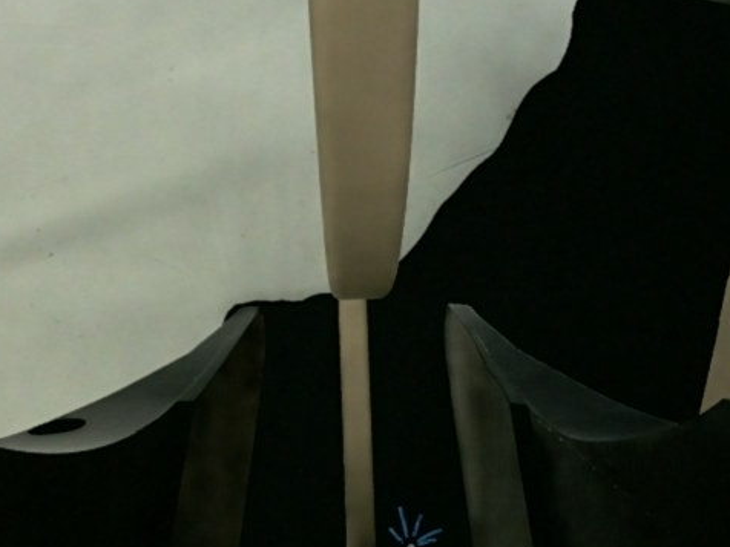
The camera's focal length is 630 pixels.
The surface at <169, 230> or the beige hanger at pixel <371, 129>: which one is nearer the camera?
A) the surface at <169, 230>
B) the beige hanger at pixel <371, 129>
B

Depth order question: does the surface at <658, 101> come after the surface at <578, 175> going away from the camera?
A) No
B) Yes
A

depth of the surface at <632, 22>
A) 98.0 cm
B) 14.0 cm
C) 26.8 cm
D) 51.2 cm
C

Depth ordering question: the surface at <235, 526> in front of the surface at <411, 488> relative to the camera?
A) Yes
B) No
A

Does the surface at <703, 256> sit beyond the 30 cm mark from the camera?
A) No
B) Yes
A

